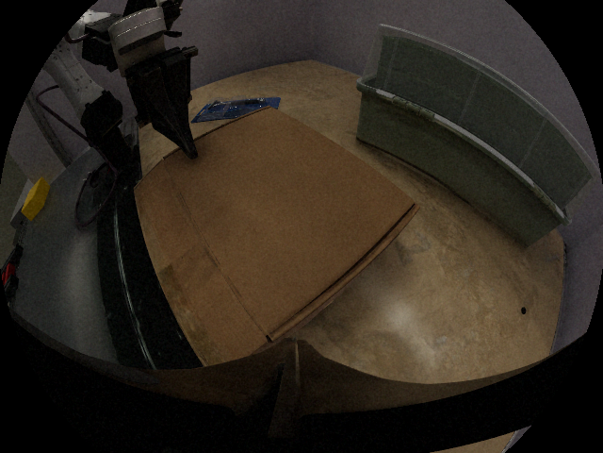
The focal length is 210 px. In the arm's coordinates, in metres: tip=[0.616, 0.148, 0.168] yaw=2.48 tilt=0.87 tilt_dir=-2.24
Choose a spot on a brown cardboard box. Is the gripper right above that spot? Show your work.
Brown cardboard box: pixel (269, 180)
Going straight down, the gripper lands at: (297, 338)
Offset right in the picture: about -0.027 m
Offset up in the picture: about 0.141 m
Picture right, in the arm's axes = (cos(yaw), sin(yaw)) = (cos(2.48), sin(2.48)) = (-0.789, 0.614)
Picture up, in the arm's axes = (-sin(yaw), cos(yaw)) = (-0.614, -0.789)
Move = offset right * picture right + offset up * picture up = -0.027 * (-0.789, 0.614) + 0.141 * (-0.614, -0.789) = (-0.065, -0.128) m
Goal = tip + move = (0.616, 0.148) + (-0.065, -0.128) = (0.551, 0.020) m
Distance to move = sqrt((-0.065)^2 + (-0.128)^2) = 0.144 m
Lined up (within 0.02 m)? 0.144 >= 0.02, so no
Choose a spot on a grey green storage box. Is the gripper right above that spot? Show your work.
Grey green storage box: pixel (465, 140)
Going straight down, the gripper lands at: (297, 338)
Offset right in the picture: about 0.221 m
Offset up in the picture: about 0.198 m
Picture right, in the arm's axes = (cos(yaw), sin(yaw)) = (cos(2.48), sin(2.48)) = (-0.789, 0.614)
Picture up, in the arm's axes = (-sin(yaw), cos(yaw)) = (-0.614, -0.789)
Move = offset right * picture right + offset up * picture up = 0.221 * (-0.789, 0.614) + 0.198 * (-0.614, -0.789) = (-0.296, -0.021) m
Goal = tip + move = (0.616, 0.148) + (-0.296, -0.021) = (0.320, 0.127) m
Distance to move = sqrt((-0.296)^2 + (-0.021)^2) = 0.297 m
Lined up (within 0.02 m)? 0.297 >= 0.02, so no
